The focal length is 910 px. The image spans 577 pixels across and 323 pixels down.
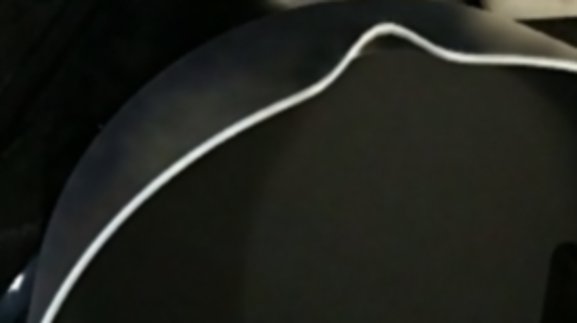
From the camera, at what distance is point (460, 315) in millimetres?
316

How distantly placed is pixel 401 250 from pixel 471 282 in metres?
0.027

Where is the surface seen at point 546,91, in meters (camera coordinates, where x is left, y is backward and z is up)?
(-0.078, -0.293, 0.022)

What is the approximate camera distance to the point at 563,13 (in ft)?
0.975

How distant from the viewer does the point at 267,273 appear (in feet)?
0.977

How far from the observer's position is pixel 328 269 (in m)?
0.301

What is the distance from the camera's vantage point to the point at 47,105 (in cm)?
28.2

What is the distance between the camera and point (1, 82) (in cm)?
27.0

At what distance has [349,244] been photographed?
0.300m

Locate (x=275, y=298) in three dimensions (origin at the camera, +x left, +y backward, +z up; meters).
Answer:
(0.004, -0.301, -0.045)

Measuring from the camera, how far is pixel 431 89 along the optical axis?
0.942 feet

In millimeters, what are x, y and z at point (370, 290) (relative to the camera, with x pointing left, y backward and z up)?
(-26, -306, -42)

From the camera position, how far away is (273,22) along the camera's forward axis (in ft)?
0.816
